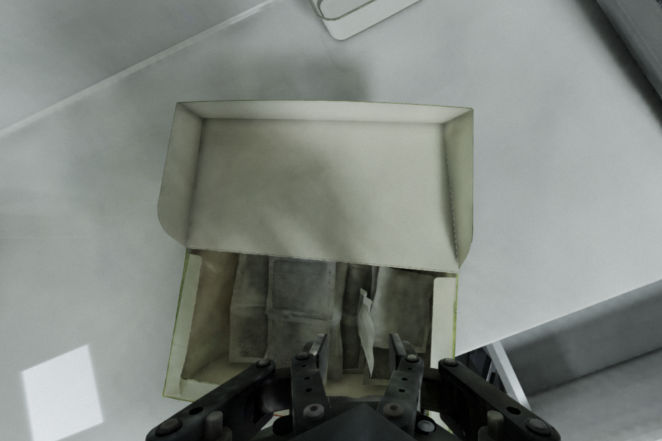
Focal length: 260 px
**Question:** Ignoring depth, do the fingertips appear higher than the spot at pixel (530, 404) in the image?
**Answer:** yes

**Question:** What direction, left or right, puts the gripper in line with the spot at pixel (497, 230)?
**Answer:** right

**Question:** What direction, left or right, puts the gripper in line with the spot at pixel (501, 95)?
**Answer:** right

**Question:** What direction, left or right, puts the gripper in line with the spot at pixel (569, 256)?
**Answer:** right

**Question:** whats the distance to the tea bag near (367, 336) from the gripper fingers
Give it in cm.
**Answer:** 5.0

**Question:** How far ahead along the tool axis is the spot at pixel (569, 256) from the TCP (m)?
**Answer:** 0.132

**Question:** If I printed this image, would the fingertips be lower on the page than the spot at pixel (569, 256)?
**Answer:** yes

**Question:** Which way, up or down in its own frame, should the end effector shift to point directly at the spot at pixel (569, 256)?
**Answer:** up

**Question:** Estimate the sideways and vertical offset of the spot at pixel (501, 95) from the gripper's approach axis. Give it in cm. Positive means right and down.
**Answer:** (18.9, -26.5)

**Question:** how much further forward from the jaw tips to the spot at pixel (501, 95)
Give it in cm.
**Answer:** 13.8

